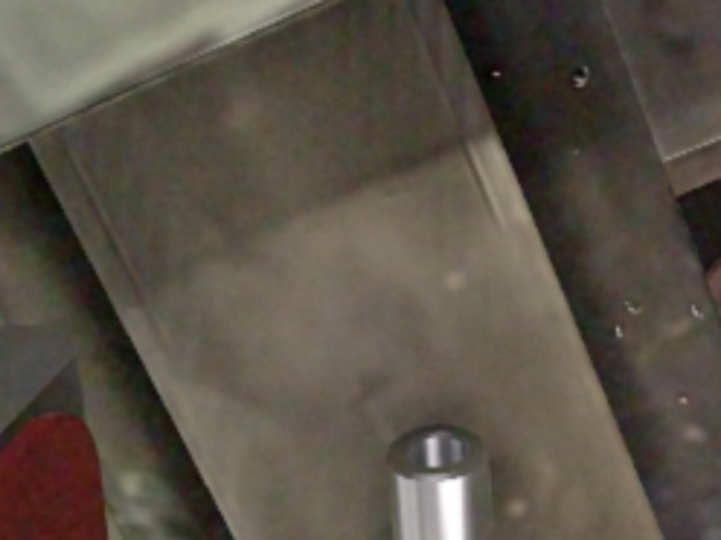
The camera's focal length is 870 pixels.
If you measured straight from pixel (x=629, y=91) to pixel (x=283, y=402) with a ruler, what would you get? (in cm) 7.4 cm
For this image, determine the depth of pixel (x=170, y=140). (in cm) 12.8 cm
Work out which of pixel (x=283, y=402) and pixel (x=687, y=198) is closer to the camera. pixel (x=283, y=402)
